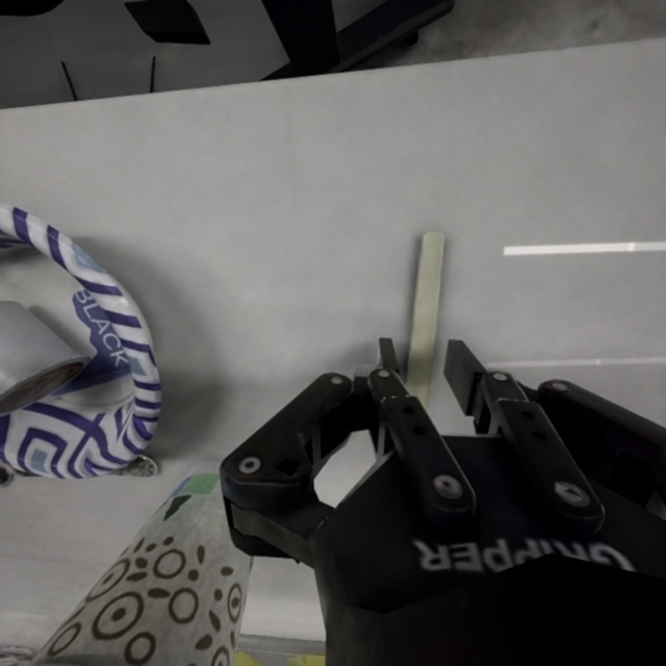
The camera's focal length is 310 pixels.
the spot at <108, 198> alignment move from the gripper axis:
Left by 161 mm, then up by 78 mm
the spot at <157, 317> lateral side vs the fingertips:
Left
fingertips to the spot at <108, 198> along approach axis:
11 mm
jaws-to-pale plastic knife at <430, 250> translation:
Right by 2 mm, then up by 54 mm, then forward by 5 mm
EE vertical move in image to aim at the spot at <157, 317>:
Up
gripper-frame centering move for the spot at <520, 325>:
Right by 54 mm, then up by 15 mm
